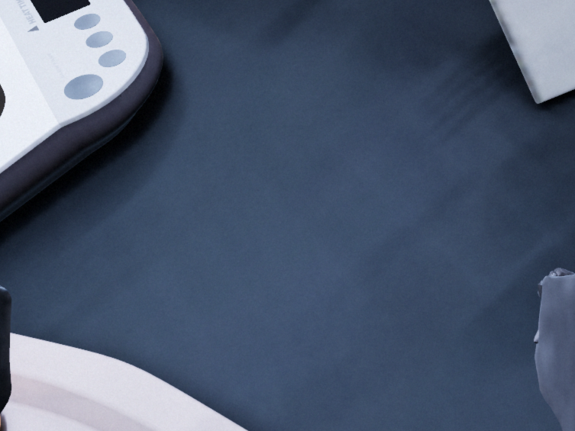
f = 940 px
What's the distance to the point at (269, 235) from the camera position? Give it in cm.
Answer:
about 29.3 centimetres
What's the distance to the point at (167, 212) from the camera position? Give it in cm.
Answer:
about 31.8 centimetres
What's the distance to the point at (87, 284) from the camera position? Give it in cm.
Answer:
about 31.5 centimetres
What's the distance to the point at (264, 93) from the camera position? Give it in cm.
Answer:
about 33.1 centimetres
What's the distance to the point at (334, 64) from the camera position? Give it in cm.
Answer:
about 32.4 centimetres
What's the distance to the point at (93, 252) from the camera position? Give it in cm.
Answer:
about 32.3 centimetres
